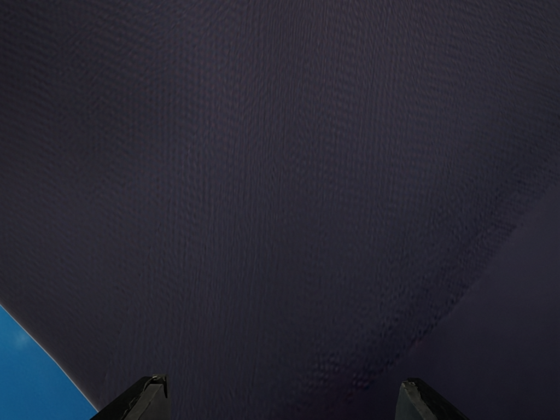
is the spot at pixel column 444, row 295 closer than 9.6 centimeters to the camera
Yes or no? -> no
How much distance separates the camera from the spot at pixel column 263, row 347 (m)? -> approx. 0.18 meters
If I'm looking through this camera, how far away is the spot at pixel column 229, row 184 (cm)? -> approx. 18 centimeters
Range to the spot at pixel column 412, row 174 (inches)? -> approx. 7 inches
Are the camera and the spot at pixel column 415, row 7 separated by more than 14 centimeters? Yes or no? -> yes
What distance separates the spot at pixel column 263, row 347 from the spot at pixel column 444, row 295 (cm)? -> approx. 8 centimeters
